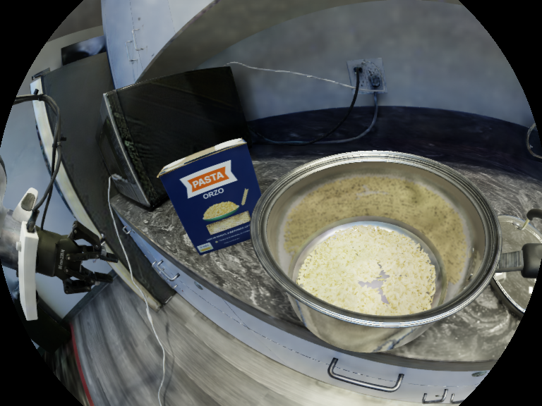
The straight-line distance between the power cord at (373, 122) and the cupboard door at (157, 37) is 733mm.
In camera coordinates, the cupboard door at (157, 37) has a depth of 361mm.
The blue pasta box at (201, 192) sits 213mm from the camera.
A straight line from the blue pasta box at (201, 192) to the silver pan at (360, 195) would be 183mm long.
